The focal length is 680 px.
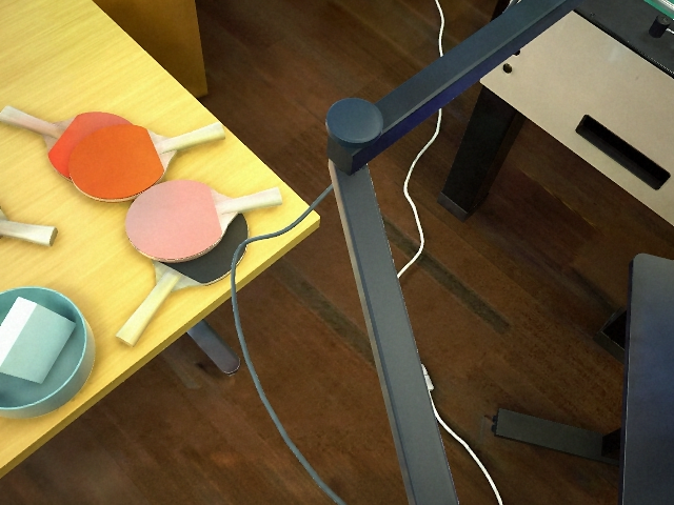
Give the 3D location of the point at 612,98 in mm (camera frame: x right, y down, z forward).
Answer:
(527, -295, 1300)

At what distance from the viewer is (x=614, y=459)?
165.3 cm

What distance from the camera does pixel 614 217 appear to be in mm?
2062

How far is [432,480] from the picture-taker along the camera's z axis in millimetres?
378

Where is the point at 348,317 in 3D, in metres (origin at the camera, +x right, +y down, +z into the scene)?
(0.030, 0.176, 1.851)

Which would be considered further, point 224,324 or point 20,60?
point 224,324

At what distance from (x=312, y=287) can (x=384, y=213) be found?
32.7 centimetres

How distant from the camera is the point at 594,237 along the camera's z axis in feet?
6.639

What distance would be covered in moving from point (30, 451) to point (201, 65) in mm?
1394

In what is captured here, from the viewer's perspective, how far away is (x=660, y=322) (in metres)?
1.032

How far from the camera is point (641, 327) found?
3.366ft

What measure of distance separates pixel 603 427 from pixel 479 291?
1.556 ft

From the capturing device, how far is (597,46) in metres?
1.250

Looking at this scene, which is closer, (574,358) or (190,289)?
(190,289)

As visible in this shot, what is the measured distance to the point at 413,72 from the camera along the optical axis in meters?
2.278

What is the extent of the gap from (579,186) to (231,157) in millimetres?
1340

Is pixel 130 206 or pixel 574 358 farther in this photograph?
pixel 574 358
